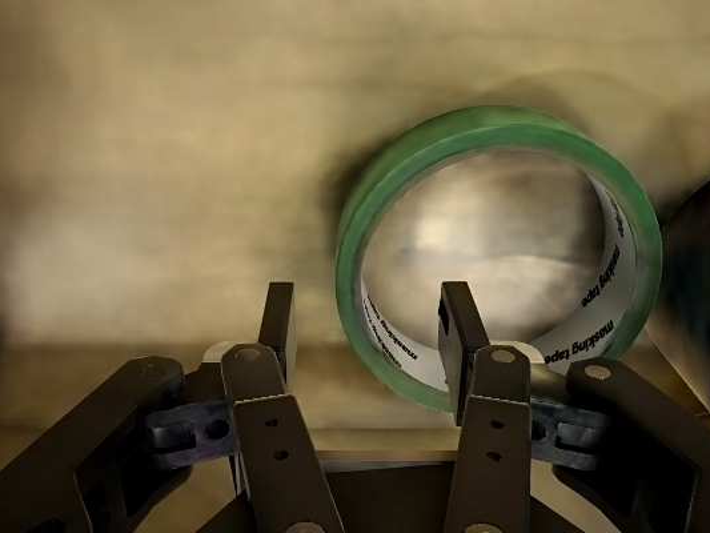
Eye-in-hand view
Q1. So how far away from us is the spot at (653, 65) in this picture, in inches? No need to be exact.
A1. In camera coordinates, the spot at (653, 65) has a depth of 8 inches.

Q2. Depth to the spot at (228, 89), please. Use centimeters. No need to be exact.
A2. Measured from the camera, the spot at (228, 89) is 19 centimeters away.

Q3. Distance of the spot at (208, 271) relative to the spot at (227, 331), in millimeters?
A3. A straight line from the spot at (227, 331) to the spot at (208, 271) would be 22 millimeters long.

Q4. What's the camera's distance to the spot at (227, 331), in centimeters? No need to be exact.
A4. The spot at (227, 331) appears at a camera distance of 23 centimeters.

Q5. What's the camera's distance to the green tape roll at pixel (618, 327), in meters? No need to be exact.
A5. The estimated depth of the green tape roll at pixel (618, 327) from the camera is 0.20 meters.

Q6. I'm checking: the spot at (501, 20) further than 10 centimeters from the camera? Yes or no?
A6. yes

